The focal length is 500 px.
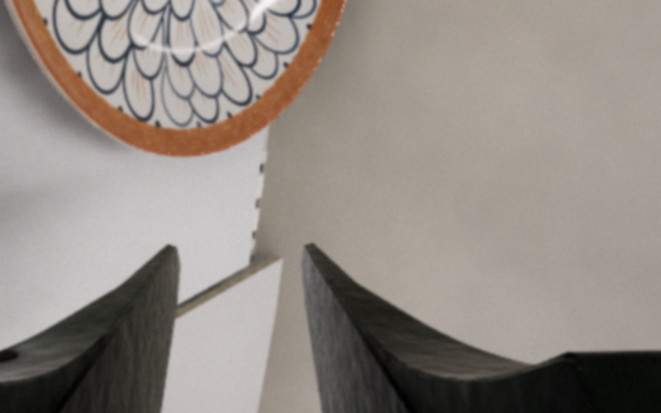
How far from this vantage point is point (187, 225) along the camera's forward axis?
0.295 metres

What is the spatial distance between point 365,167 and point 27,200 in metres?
0.222

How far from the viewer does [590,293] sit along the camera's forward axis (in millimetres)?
336

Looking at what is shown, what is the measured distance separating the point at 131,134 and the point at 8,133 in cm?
4.8

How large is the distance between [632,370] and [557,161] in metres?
0.302

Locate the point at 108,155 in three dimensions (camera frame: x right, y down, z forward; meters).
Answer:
(-0.112, -0.026, 0.225)

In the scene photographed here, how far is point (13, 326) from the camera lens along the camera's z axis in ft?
0.703

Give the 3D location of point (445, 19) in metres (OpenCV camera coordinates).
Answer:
(0.060, -0.111, 0.307)

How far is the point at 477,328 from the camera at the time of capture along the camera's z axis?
371 millimetres

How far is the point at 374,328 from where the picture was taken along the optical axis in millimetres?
86

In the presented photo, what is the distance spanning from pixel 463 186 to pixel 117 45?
230 millimetres

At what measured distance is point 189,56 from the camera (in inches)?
9.10

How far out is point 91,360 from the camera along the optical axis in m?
0.070

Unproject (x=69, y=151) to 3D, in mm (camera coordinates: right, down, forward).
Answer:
(-121, -25, 206)

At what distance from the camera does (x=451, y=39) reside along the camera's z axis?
310mm

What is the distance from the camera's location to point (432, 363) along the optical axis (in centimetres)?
6.7
